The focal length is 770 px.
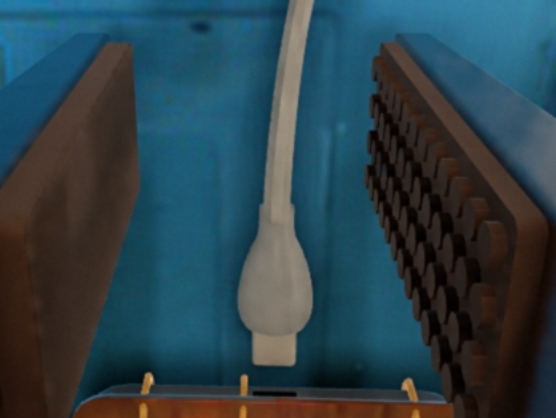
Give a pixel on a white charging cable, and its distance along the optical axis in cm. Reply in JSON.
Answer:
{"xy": [290, 88], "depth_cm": 12.5}

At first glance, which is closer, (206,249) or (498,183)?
(498,183)

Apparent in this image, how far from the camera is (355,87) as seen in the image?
0.132 metres

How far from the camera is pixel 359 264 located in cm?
14.6

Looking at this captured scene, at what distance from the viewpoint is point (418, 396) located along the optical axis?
0.484 feet

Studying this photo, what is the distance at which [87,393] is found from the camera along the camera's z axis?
0.509ft

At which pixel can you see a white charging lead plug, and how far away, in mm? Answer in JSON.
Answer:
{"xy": [270, 297], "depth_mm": 138}

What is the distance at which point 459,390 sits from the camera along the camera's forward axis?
61 millimetres

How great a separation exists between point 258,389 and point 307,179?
0.136ft

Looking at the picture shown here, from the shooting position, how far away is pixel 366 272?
146 mm

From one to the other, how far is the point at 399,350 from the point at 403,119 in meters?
0.084

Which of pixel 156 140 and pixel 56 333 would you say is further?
pixel 156 140

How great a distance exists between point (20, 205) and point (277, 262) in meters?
0.088

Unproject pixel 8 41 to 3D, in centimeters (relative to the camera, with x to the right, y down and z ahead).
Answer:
(-4.5, -2.8, 12.6)

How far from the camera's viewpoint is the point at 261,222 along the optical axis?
0.443ft

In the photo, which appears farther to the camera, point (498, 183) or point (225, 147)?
point (225, 147)

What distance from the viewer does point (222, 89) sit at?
0.429 ft

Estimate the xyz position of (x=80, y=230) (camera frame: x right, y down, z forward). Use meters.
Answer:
(-0.017, 0.002, 0.065)

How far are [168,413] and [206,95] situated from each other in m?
0.058
